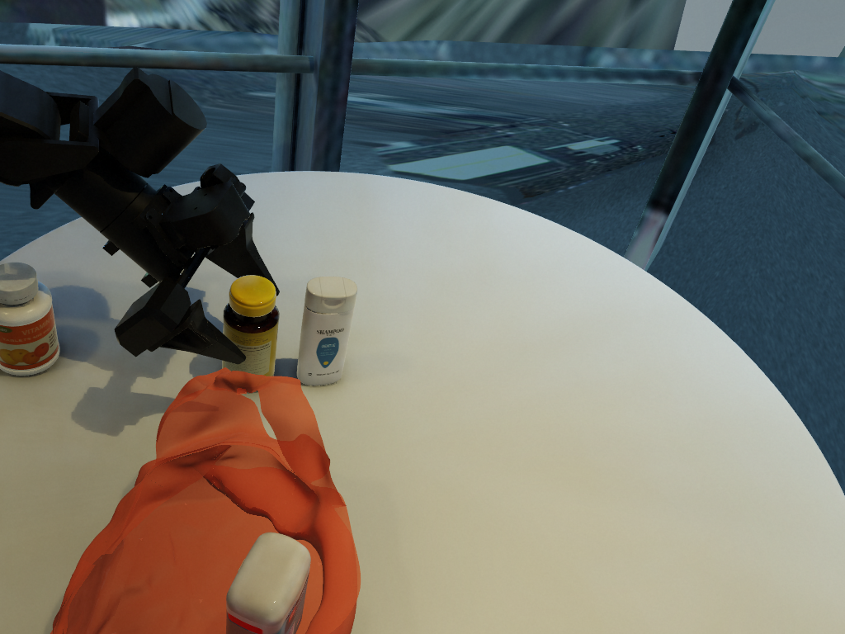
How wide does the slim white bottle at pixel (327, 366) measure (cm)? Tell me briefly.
About 4.6 centimeters across.
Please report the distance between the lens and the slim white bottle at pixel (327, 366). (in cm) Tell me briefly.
78.0 centimeters.
